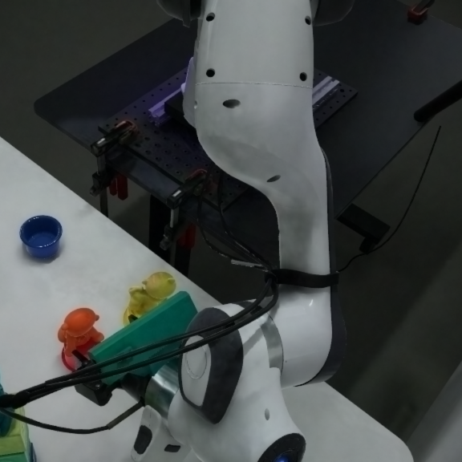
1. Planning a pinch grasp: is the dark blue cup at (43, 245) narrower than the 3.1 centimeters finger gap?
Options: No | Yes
No
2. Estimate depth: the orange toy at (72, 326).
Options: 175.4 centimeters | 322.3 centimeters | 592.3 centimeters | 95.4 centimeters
95.4 centimeters
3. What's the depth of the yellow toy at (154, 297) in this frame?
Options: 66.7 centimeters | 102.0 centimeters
102.0 centimeters
